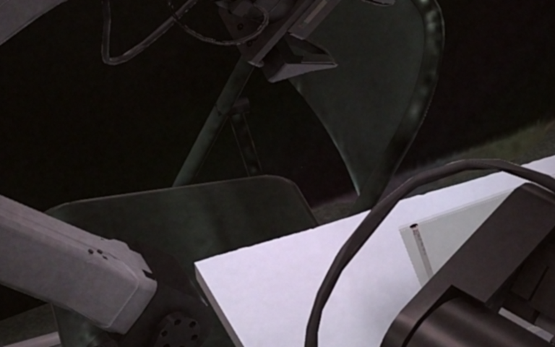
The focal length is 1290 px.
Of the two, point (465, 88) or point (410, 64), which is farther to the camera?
point (465, 88)

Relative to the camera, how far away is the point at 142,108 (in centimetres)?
201.7

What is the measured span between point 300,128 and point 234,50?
0.22 m

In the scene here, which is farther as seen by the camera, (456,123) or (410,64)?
(456,123)

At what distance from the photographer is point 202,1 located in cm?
193.4

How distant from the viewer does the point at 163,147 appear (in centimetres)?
206.6

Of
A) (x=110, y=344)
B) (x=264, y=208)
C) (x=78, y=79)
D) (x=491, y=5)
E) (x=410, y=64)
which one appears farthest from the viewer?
(x=491, y=5)

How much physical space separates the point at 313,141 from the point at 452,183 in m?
0.41

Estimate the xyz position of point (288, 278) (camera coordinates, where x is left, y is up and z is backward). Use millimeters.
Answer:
(-11, -101, -1238)

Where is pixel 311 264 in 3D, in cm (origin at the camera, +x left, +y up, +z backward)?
(-3.3, -8.9, -125.3)

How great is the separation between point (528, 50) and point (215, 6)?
597 millimetres

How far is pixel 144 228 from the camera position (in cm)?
164.7

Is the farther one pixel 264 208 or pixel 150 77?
pixel 150 77

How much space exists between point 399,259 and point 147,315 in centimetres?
34.1

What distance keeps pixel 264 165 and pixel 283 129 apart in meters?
0.07

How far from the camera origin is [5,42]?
6.083 ft

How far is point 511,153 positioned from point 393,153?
1.03 m

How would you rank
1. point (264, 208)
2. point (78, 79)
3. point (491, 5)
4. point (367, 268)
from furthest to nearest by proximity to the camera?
point (491, 5) > point (78, 79) > point (264, 208) > point (367, 268)

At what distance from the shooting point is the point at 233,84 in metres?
1.71

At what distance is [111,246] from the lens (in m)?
0.99

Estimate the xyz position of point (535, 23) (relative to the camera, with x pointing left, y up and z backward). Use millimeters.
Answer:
(-443, 257, -2202)

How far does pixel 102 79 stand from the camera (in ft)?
6.45

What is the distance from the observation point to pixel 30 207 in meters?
2.01
